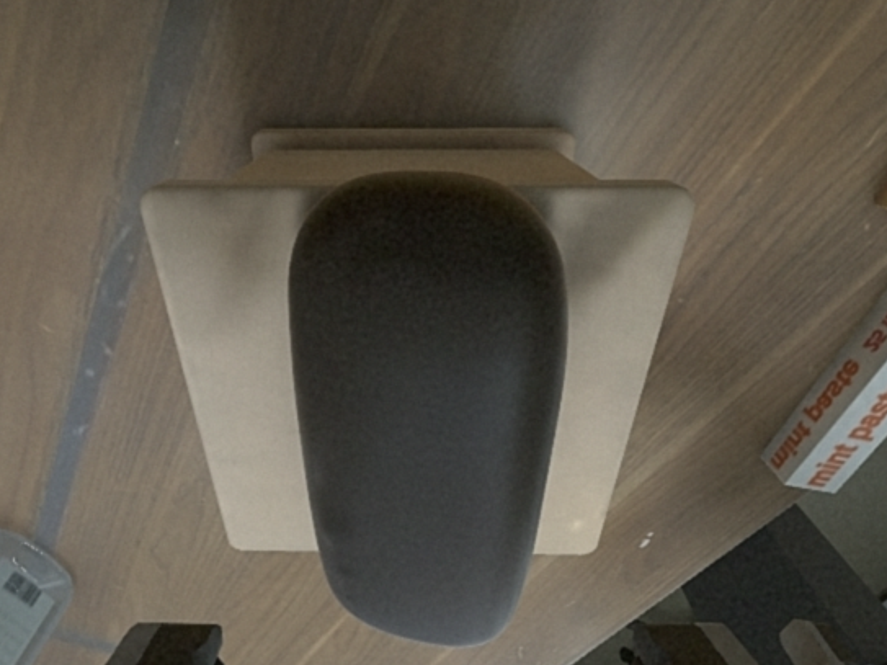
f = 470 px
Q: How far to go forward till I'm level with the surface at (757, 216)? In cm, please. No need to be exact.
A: 16
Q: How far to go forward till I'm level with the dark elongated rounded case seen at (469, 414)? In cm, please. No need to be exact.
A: 2
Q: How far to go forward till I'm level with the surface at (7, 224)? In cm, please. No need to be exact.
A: 17
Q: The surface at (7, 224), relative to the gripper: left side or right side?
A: left
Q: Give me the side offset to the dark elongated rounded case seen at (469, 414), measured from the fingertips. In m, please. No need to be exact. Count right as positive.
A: 0.01
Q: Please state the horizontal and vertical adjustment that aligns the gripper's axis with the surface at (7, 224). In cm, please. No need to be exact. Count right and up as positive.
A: [-21, 8]
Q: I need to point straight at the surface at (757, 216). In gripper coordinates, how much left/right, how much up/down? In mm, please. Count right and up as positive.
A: [176, 82]
